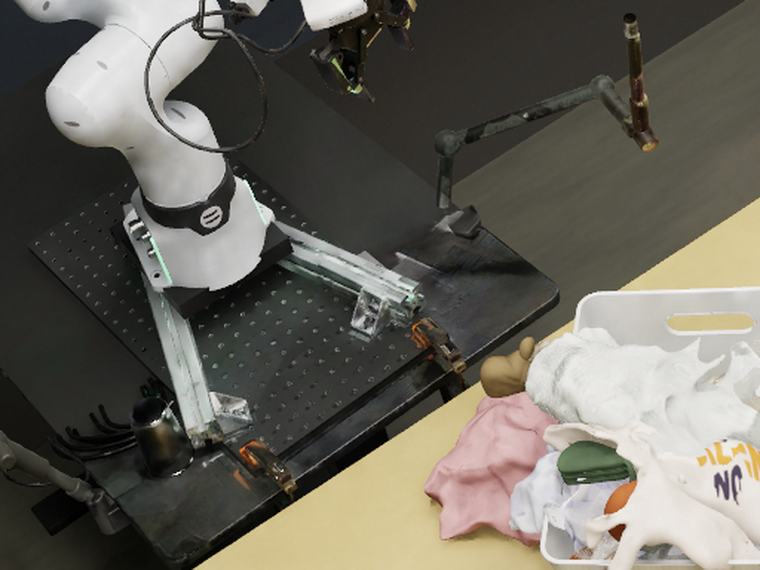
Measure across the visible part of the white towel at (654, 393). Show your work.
Physical size ~ 23.3 cm
Opposite edges: (525, 381), (740, 401)
Size in pixels = sqrt((740 - 525)**2 + (401 - 381)**2) = 216 px
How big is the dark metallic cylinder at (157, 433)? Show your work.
Physical size ~ 10.6 cm
Opposite edges: (141, 400), (178, 474)
Size in pixels = sqrt((178 - 141)**2 + (474 - 400)**2) = 83 px
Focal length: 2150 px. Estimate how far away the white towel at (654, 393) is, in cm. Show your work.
Depth = focal length * physical size / size in pixels = 2150 * 23.3 / 216 = 231.9 cm
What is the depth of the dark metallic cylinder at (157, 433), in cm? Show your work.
Depth = focal length * physical size / size in pixels = 2150 * 10.6 / 83 = 274.6 cm
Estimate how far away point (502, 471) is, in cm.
247.0
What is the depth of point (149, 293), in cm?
283.6
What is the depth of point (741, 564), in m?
2.17
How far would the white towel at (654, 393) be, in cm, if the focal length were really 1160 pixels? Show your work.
Depth = focal length * physical size / size in pixels = 1160 * 23.3 / 216 = 125.1 cm
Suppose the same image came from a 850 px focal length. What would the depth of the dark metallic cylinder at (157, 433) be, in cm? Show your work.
Depth = focal length * physical size / size in pixels = 850 * 10.6 / 83 = 108.6 cm
